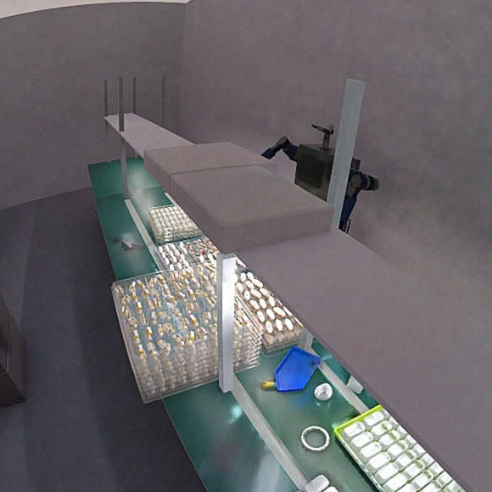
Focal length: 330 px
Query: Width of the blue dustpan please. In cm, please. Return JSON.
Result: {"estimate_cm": 12.8}
